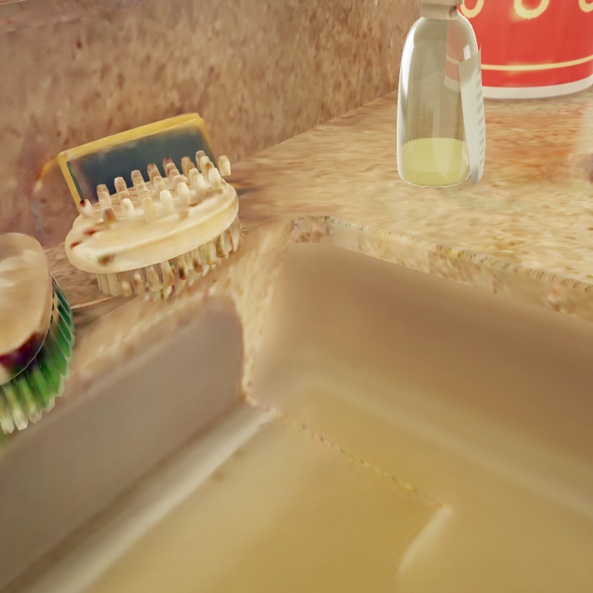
| foreground pick, the oval wooden knobbed brush seen at (150, 220) vs the clear soap pump bottle seen at (446, 156) | The oval wooden knobbed brush. |
| camera range to pixel (202, 245) | 0.345 metres. |
| true distance pixel (80, 155) to pixel (482, 322) | 0.260 metres. |
| distance from camera to pixel (449, 287) | 0.351 metres. |
